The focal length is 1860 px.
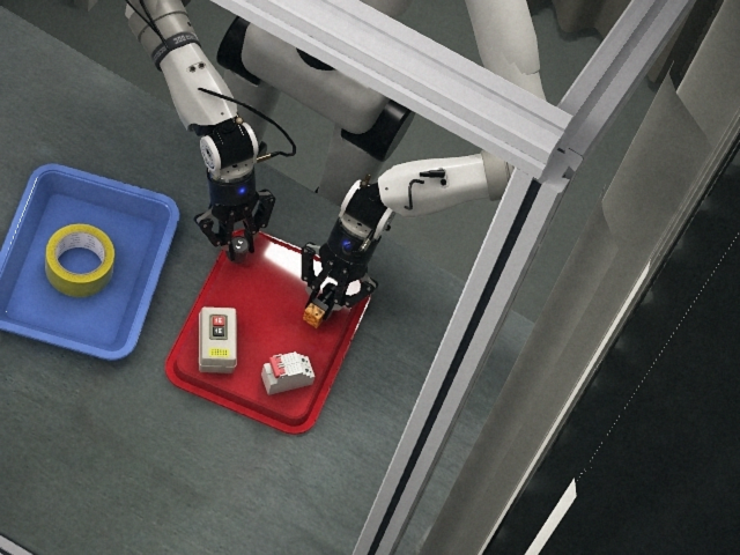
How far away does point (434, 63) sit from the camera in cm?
139.0

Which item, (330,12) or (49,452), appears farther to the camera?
(49,452)

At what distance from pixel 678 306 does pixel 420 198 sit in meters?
1.37

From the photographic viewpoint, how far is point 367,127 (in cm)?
324.3

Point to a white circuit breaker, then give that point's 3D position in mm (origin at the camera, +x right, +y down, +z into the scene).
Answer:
(274,382), at (-151, 165, 2934)

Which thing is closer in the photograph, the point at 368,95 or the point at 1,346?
the point at 1,346

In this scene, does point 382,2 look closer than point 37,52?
Yes

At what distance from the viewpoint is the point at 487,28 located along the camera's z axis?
9.228 feet

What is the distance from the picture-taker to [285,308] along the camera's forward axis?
304.6cm

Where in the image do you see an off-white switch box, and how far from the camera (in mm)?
(214, 319), 2955 mm

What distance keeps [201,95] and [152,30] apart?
0.14 metres

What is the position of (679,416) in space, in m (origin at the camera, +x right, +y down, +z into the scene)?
(0.658, 0.296, 3.955)

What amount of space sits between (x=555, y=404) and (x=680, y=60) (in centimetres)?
247.2

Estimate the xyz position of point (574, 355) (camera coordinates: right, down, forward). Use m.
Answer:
(0.206, 0.079, 1.873)

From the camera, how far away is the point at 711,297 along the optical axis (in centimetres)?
411.4

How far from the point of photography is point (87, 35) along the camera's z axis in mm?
4191

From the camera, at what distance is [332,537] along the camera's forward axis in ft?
9.49

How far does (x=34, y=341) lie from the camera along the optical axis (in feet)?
9.76

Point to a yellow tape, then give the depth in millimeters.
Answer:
(63, 237), 3009 millimeters

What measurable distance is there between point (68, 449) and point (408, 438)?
119.5 cm
